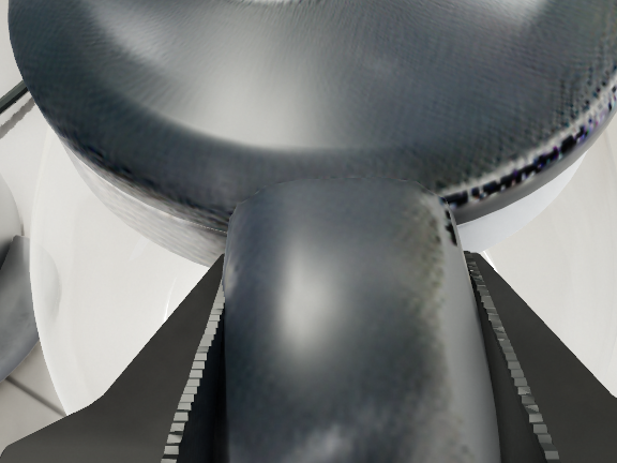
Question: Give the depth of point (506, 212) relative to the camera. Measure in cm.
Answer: Estimated at 8.2 cm.

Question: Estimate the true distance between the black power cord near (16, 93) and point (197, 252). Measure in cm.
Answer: approx 26.2 cm

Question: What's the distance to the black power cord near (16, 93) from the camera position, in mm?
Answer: Estimated at 307 mm.

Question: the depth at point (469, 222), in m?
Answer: It's about 0.079 m away.

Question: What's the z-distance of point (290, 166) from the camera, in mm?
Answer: I'd say 72 mm.

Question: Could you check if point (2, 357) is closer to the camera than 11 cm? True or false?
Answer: False

